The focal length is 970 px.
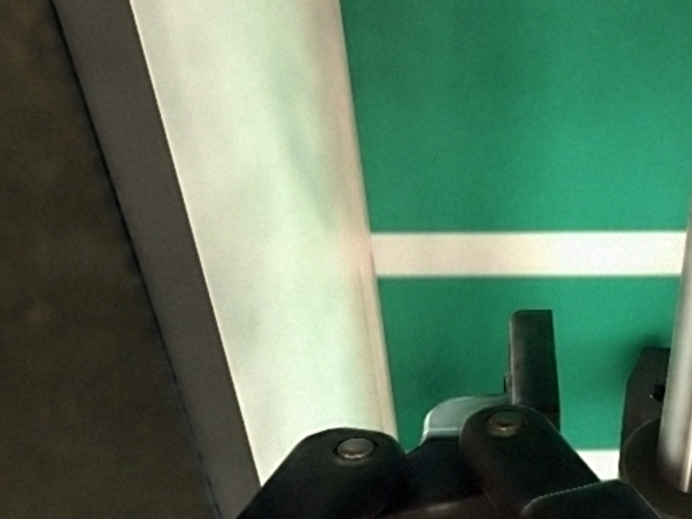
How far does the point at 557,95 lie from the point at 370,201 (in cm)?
5.6

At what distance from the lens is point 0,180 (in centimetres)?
12.2

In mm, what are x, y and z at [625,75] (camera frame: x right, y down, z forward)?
(66, -43, 222)

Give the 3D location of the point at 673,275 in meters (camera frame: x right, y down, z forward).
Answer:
(0.090, 0.004, 0.255)

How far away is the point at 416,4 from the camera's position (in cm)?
22.0

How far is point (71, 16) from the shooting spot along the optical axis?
10.9 cm

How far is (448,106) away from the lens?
0.767ft

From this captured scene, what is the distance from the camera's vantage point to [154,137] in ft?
0.383

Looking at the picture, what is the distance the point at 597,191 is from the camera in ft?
0.793

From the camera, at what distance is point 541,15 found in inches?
8.51

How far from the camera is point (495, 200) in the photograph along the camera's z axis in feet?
0.814

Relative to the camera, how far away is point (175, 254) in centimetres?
12.7

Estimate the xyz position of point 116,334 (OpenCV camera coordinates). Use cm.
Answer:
(-2.9, 1.0, 13.5)

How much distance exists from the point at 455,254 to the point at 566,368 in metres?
0.053
